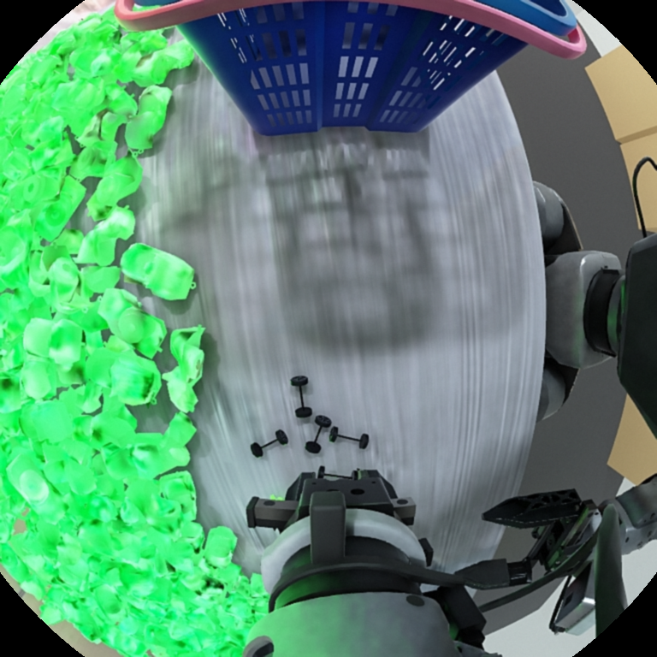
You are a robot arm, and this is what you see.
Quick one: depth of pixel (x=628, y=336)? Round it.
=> Pixel (x=628, y=336) has a depth from the camera of 0.14 m.
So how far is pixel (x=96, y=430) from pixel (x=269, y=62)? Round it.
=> The estimated distance from pixel (x=269, y=62) to pixel (x=96, y=430) is 0.24 m.
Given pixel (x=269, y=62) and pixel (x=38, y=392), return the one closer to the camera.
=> Of pixel (x=38, y=392) and pixel (x=269, y=62), the one nearer the lens is pixel (x=269, y=62).
